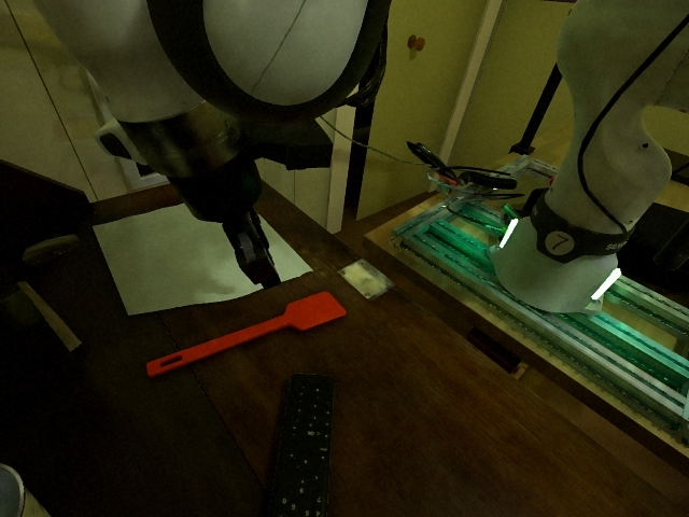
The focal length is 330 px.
Now find how far the spatula at (298,316) is from the black remote control at (307,471). Measure in millimetres. Use a full sentence.
Answer:
The distance of the black remote control at (307,471) from the spatula at (298,316) is about 204 mm.
Now find how far the surface at (688,86) is from the surface at (559,265). Measure in millimetres. Use a full sentence.
Answer:
The distance of the surface at (559,265) from the surface at (688,86) is about 231 mm.
Now find how far the surface at (649,12) is from the surface at (242,209). Measure in millimetres. Use a full sentence.
Answer:
The distance of the surface at (242,209) from the surface at (649,12) is about 423 mm.
Now find how far the surface at (251,340) is from the surface at (374,141). Measure in millimetres. Use a full sentence.
Answer:
The distance of the surface at (374,141) from the surface at (251,340) is about 1506 mm.
How far is the black remote control at (307,471) from me, looking through this camera in millimetres? Use a full sentence.
Answer:
Looking through the camera, the black remote control at (307,471) is about 331 mm away.
How far away does the spatula at (298,316) sit from the point where this was shot in millimetres? Use a full sentence.
Answer:
In this image, the depth of the spatula at (298,316) is roughly 488 mm.
Could you estimate how much farther the surface at (251,340) is from the camera than the surface at (242,209) in millimetres? Use a full sentence.
Answer:
From the camera, the surface at (251,340) is more distant than the surface at (242,209) by 155 mm.
What's nearer the camera in this picture, the surface at (374,141) or the surface at (649,12)? Use a full sentence.
Answer:
Between the surface at (649,12) and the surface at (374,141), the nearer to the camera turns out to be the surface at (649,12).
